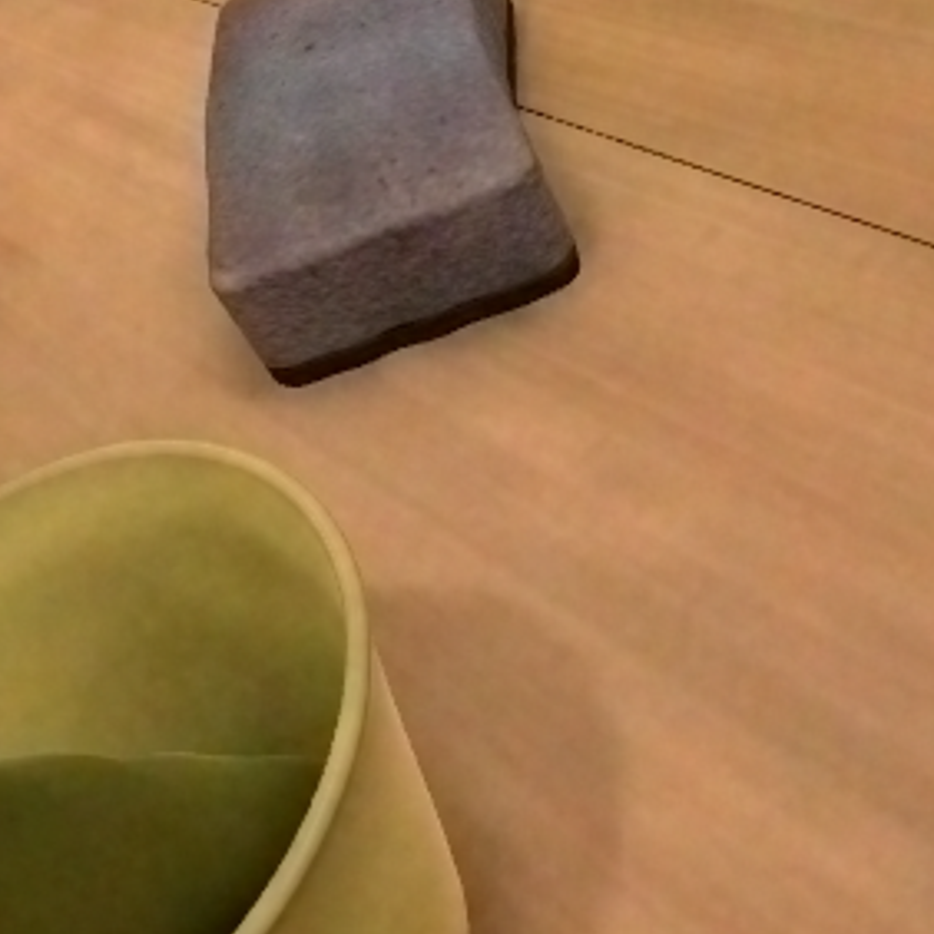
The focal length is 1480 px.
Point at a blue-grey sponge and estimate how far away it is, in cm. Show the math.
Position in the image: (312, 256)
Endpoints: (208, 208), (516, 94)
Span in pixels = √((516 − 208)² + (208 − 94)²) = 328 px
Actual span ≈ 6.4 cm
Depth = focal length × actual span ÷ span in pixels = 1480 × 6.4 ÷ 328 = 28.9 cm
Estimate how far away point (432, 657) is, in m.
0.232
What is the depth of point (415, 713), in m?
0.226
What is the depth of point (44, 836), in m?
0.121
